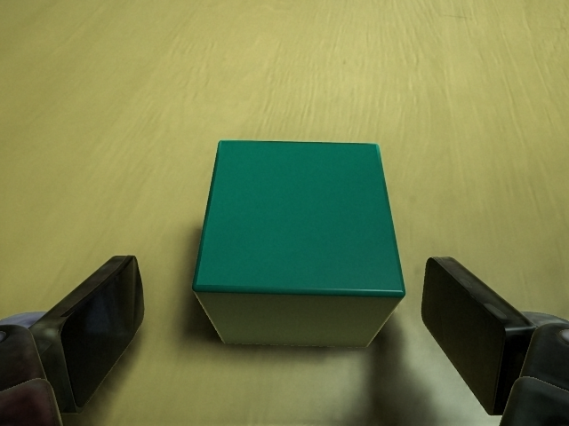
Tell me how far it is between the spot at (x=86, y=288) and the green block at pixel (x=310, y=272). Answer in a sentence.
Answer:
A straight line from the spot at (x=86, y=288) to the green block at pixel (x=310, y=272) would be 5.3 cm long.
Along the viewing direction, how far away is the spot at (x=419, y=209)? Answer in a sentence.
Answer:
The camera is separated from the spot at (x=419, y=209) by 15.5 cm.
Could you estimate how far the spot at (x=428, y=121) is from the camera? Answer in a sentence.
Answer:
The range from the camera to the spot at (x=428, y=121) is 18.8 cm.
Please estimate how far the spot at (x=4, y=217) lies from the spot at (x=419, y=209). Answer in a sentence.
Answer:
A string stretched from the spot at (x=4, y=217) to the spot at (x=419, y=209) would measure 18.2 cm.
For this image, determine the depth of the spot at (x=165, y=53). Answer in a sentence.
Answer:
The spot at (x=165, y=53) lies at roughly 22.4 cm from the camera.
